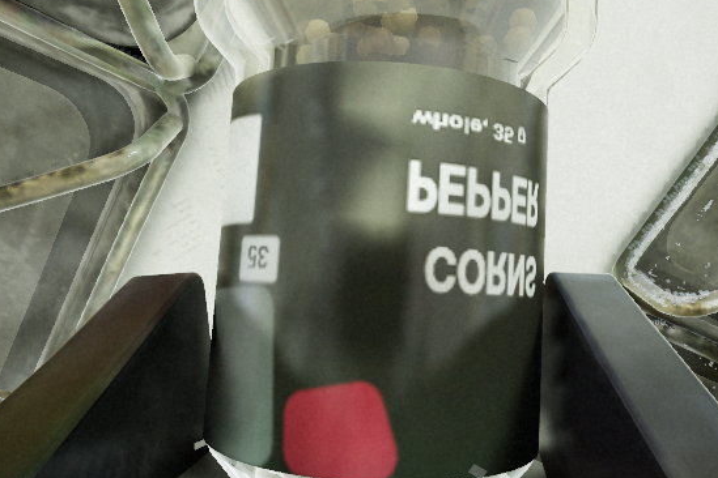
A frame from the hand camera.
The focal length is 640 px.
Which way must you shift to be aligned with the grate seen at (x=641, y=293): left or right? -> I'd say right.
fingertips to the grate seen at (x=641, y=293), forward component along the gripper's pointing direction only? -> 16.3 centimeters forward.
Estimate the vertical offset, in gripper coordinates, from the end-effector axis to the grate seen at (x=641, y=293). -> Move the gripper 6.4 centimeters down.
